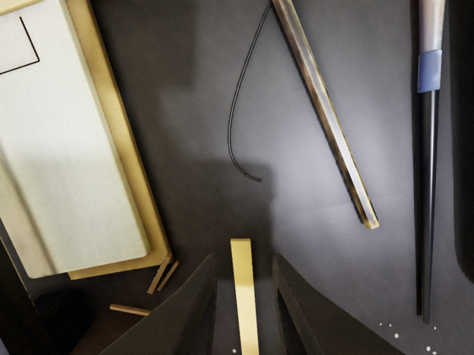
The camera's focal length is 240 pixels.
the short tan wood strip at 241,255 ahead of fingertips along the gripper's pointing direction	2.1cm
in-plane offset from the gripper's centerline to the paintbrush	Right: 8.0cm and up: 7.4cm
point 95,284 side relative to gripper (left/right)	Left
fingers to point 95,284 forward along the tool axis	2.5cm
the short tan wood strip lateral displacement from the fingertips	Left: 0.1cm
planar TCP move to point 447,37	Right: 8.9cm and up: 9.6cm
point 152,176 horizontal side vs hand	Left
end effector to the paintbrush axial	2.6cm
